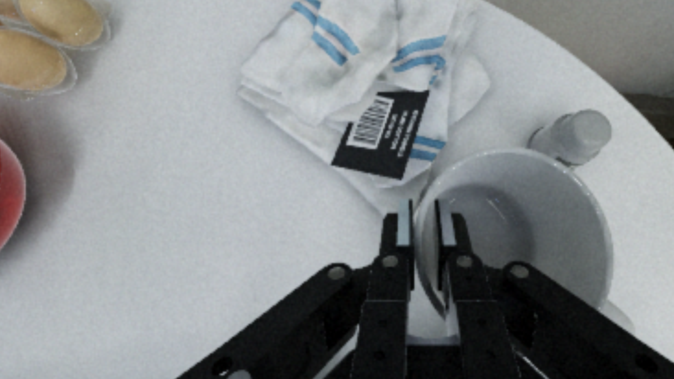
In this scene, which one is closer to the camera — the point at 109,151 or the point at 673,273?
the point at 673,273

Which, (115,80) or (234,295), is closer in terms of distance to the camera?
(234,295)

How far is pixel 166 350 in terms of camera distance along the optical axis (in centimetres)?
29.9

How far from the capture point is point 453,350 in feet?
0.29

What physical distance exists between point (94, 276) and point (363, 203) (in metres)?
0.20

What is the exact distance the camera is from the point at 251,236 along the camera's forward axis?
11.80 inches

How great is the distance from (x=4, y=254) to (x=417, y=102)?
0.33 metres

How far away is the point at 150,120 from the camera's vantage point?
1.087ft

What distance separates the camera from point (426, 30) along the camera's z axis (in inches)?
9.66

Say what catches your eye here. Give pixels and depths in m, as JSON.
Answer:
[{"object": "black tag", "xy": [372, 131], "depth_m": 0.251}]

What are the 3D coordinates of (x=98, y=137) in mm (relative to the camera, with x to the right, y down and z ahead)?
(-187, -52, 337)

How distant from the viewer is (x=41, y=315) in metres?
0.32

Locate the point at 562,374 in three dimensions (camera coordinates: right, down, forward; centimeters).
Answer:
(6.7, 5.2, 9.5)

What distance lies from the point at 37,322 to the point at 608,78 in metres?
1.14

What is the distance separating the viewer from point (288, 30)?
286 millimetres

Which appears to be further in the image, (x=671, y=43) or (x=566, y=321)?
(x=671, y=43)

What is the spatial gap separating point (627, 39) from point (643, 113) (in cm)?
45.8

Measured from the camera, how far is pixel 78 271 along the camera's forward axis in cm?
32.1
